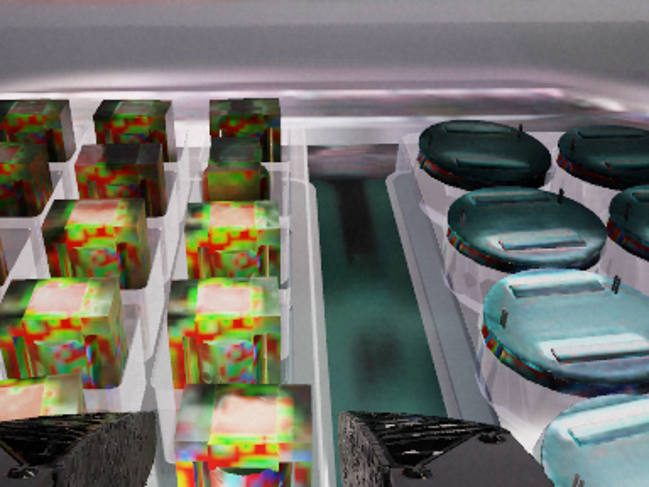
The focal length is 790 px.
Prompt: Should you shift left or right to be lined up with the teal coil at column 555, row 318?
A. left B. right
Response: B

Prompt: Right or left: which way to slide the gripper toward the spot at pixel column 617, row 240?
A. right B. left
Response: A

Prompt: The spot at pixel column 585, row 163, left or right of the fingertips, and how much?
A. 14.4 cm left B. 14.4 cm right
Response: B

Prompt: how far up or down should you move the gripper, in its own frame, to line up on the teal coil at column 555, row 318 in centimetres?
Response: 2.0 cm up.

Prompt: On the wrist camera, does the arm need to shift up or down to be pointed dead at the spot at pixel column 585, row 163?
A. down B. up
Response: B

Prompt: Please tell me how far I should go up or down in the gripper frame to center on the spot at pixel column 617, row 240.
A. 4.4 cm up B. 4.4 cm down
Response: A

